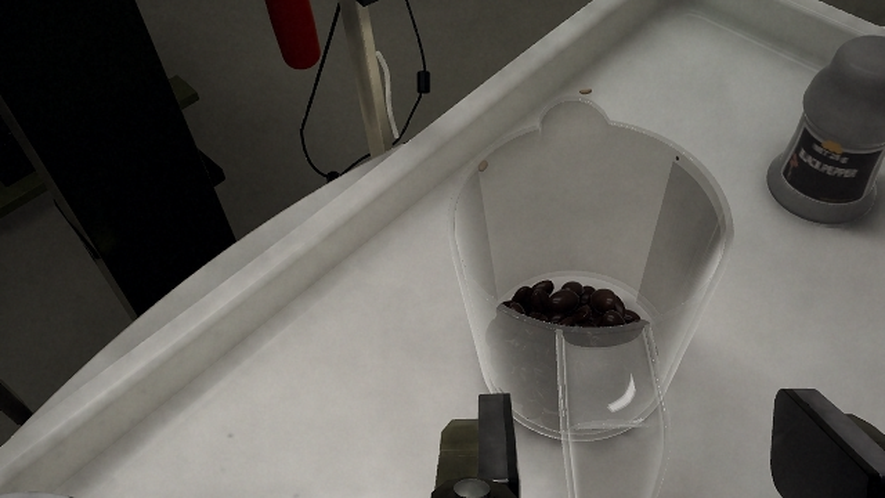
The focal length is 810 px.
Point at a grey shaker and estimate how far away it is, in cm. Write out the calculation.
Location: (827, 133)
Opposite edges: (813, 221), (854, 37)
Apparent size = √((854 - 813)² + (221 - 37)²) = 189 px
Physical size ≈ 7.6 cm
Distance = focal length · physical size / apparent size = 810 · 7.6 / 189 = 32.6 cm
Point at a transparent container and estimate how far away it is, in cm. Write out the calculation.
Location: (664, 257)
Opposite edges: (530, 428), (622, 121)
Apparent size = √((622 - 530)² + (428 - 121)²) = 320 px
Physical size ≈ 10.5 cm
Distance = focal length · physical size / apparent size = 810 · 10.5 / 320 = 26.6 cm
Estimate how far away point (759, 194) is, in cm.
34.9
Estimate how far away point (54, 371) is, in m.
1.170
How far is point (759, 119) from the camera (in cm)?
37.7
